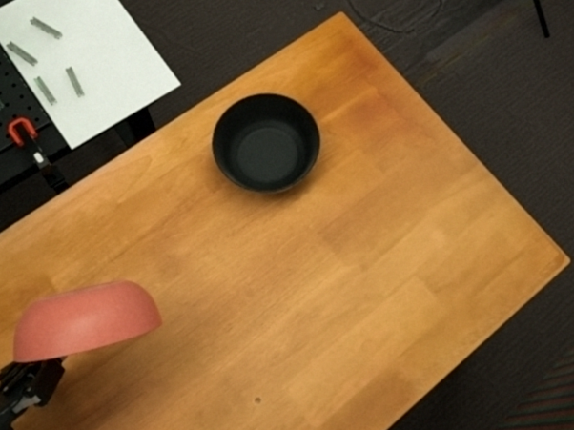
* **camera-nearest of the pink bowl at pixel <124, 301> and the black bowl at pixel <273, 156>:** The pink bowl.
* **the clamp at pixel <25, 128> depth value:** 4.1 feet.
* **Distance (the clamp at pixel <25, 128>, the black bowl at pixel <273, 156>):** 1.3 feet.
